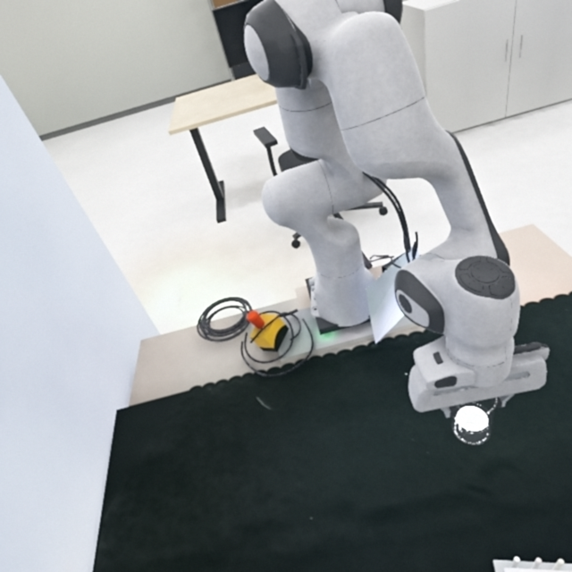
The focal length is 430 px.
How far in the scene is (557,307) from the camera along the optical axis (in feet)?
3.13

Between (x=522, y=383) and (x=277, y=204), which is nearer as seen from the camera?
(x=522, y=383)

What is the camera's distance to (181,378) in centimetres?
106.0

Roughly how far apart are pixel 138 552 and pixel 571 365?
89.3cm

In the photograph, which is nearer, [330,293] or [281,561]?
[281,561]

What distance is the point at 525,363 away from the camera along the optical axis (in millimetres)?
617

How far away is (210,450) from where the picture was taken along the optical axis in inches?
34.89

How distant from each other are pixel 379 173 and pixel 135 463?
77.1 cm

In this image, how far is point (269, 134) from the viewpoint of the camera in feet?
7.41

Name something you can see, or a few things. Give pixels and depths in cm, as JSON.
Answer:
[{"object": "emergency stop box", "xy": [271, 333], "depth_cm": 101.6}]

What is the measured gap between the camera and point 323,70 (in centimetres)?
52.3

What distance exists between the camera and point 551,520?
655 mm

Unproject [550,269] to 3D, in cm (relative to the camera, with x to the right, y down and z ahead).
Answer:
(65.0, -4.1, 104.5)

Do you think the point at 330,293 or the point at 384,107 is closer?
the point at 384,107

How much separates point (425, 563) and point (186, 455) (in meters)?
0.49

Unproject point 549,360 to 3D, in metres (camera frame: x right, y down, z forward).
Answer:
(0.531, 0.151, 0.860)

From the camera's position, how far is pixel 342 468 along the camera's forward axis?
79.3 centimetres

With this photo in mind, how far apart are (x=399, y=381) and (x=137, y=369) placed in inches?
26.28
